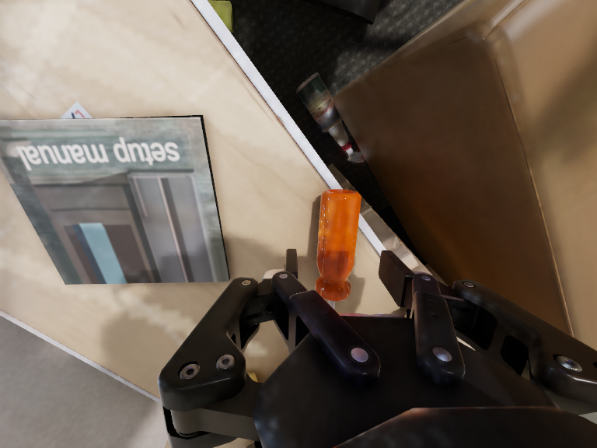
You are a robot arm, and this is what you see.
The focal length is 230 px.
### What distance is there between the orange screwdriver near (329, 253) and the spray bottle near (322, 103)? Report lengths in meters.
0.667 metres

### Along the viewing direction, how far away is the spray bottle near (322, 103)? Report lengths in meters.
0.702 metres

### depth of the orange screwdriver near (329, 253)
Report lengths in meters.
0.168 metres

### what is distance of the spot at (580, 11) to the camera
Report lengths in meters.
0.135 metres

